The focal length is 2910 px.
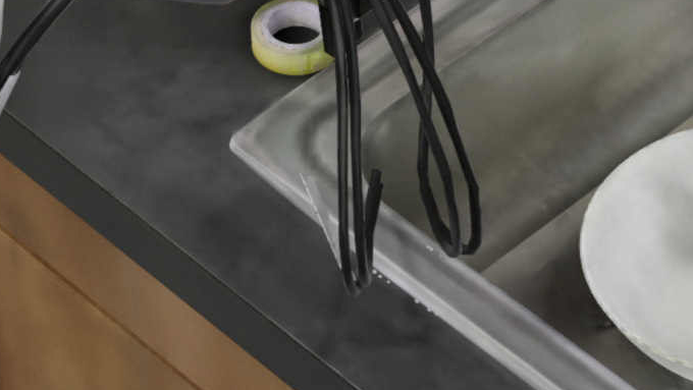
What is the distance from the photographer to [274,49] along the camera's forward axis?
1464 mm

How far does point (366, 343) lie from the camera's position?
1347 mm

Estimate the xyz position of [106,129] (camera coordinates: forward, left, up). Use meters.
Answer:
(1.446, 0.119, 0.032)

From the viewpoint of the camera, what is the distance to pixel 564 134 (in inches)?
62.77

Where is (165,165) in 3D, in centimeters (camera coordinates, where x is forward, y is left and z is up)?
(142.8, 8.9, 1.5)

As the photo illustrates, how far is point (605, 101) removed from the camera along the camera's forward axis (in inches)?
63.39

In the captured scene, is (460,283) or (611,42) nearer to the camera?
(460,283)

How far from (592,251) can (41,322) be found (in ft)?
1.112

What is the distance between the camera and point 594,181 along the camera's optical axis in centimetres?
159.2

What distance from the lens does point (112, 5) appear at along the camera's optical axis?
1509 mm

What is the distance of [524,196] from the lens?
1.578 metres

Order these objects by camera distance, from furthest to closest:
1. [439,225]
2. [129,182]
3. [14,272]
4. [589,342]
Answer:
[14,272]
[589,342]
[129,182]
[439,225]

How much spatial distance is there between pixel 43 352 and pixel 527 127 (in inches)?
12.15

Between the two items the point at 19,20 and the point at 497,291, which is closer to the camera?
the point at 497,291

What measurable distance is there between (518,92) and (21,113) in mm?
268

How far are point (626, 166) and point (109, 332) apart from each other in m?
0.293

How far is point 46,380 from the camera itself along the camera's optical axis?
5.479 ft
